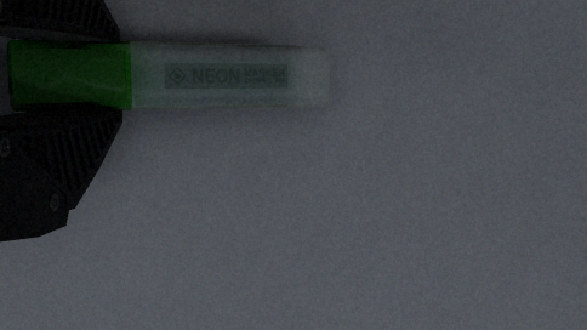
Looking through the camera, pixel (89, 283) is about 0.229 meters away.
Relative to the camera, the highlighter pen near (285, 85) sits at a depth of 0.221 meters.
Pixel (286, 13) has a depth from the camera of 0.245 meters.
